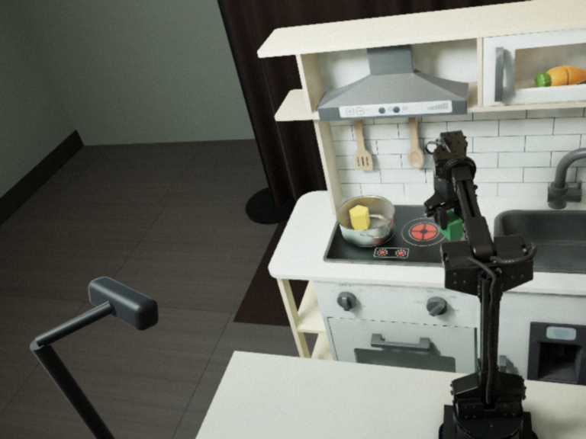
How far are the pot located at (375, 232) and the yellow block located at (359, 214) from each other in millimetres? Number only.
69
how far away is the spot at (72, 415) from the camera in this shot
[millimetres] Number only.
1678
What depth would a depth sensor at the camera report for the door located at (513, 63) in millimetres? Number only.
930
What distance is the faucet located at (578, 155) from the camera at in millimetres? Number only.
1049
